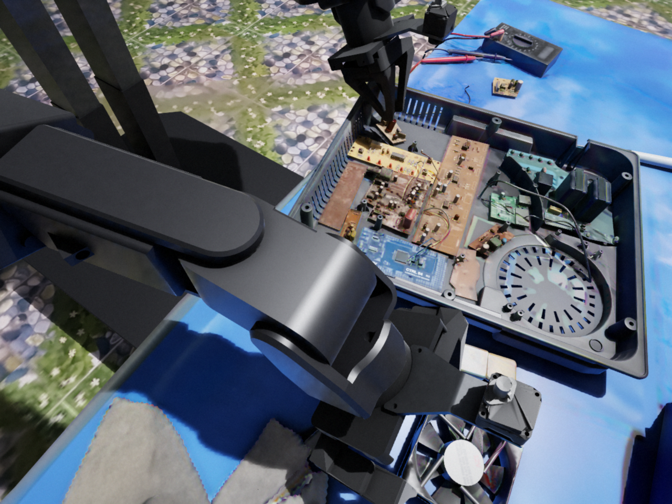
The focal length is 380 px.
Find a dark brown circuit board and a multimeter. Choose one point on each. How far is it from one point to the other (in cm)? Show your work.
Dark brown circuit board: pixel (400, 210), depth: about 44.8 cm
Multimeter: pixel (536, 62), depth: about 61.6 cm
Difference in the image plane: about 36.2 cm
Depth difference = 61.6 - 44.8 = 16.8 cm
Distance = sqrt(difference in the image plane^2 + depth difference^2) = sqrt(36.2^2 + 16.8^2) = 39.9 cm
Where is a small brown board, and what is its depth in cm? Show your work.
Pixel: (460, 273)
Edge pixels: (452, 273), (479, 275)
Size in the image = sqrt((479 - 452)^2 + (275 - 273)^2) = 27 px
Actual size: about 3.0 cm
Depth = focal length * actual size / size in the image = 380 * 3.0 / 27 = 42.2 cm
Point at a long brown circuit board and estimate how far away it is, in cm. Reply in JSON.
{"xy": [442, 215], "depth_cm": 44.9}
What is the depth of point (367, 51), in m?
0.403
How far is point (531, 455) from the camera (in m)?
0.331
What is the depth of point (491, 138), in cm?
51.5
